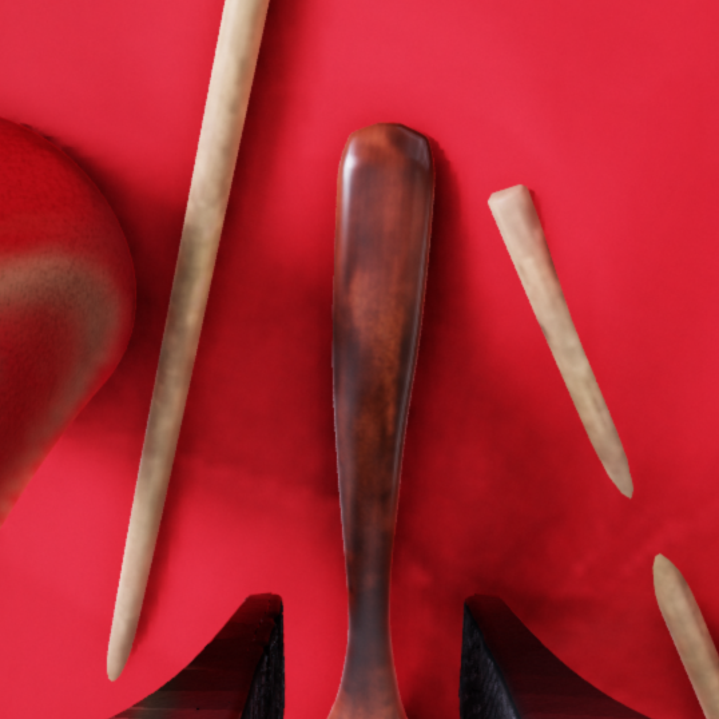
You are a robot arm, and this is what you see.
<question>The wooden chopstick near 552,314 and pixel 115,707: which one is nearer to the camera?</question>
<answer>The wooden chopstick near 552,314</answer>
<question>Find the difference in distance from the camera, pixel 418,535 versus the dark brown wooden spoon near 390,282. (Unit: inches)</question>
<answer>About 1.2 in</answer>
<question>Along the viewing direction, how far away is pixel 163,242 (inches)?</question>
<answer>About 7.2 in</answer>
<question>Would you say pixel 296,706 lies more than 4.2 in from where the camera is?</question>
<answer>Yes</answer>
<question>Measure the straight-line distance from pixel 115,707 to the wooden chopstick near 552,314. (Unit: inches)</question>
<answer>About 5.3 in</answer>
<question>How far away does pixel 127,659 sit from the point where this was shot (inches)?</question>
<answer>About 8.9 in</answer>
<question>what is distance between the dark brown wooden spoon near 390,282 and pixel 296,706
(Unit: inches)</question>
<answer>About 4.1 in</answer>
